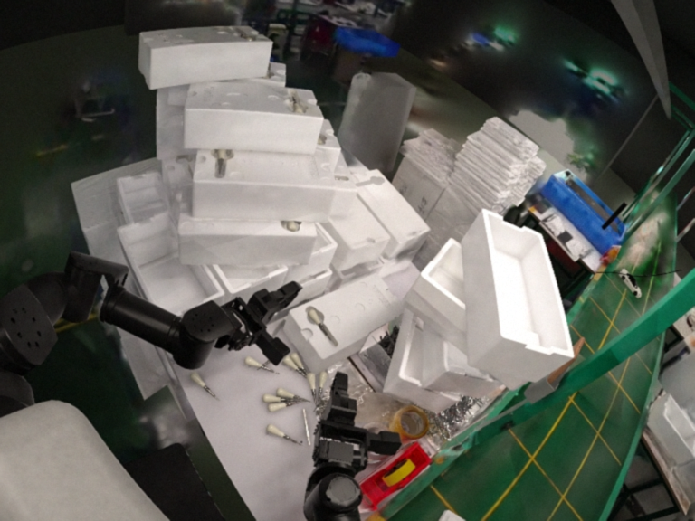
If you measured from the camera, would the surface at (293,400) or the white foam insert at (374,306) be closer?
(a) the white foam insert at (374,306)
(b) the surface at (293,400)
b
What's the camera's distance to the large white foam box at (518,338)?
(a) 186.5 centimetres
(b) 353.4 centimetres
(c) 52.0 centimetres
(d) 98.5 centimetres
c
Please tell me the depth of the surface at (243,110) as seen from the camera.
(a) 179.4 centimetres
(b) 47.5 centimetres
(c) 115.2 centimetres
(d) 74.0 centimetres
d
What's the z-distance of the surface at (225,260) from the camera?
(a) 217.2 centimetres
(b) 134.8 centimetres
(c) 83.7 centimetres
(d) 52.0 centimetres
c
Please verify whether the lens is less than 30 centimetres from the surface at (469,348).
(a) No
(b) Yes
a
